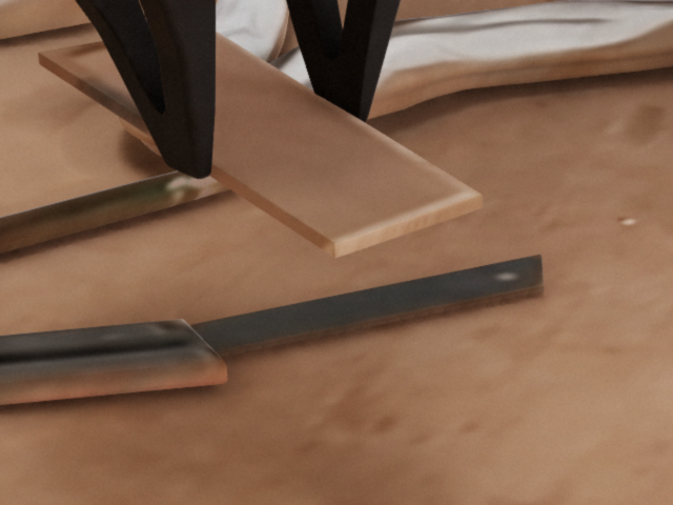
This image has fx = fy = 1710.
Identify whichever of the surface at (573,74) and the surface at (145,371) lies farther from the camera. The surface at (573,74)
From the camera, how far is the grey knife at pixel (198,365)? 40.3 cm
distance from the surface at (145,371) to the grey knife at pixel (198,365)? 1.2 cm
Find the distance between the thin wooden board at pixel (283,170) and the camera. 35.8 cm
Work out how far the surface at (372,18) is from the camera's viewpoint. 36.5 cm
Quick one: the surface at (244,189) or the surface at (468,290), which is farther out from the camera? The surface at (468,290)
